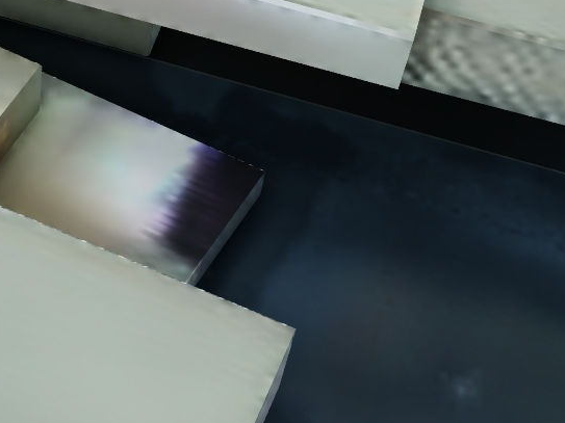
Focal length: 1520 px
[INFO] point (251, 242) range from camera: 28 centimeters.
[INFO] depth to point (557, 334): 28 centimeters.
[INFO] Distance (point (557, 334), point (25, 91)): 11 centimeters.
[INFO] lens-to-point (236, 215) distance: 28 centimeters.
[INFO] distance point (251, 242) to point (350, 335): 3 centimeters.
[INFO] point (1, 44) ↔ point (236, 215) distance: 6 centimeters.
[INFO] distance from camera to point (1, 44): 30 centimeters.
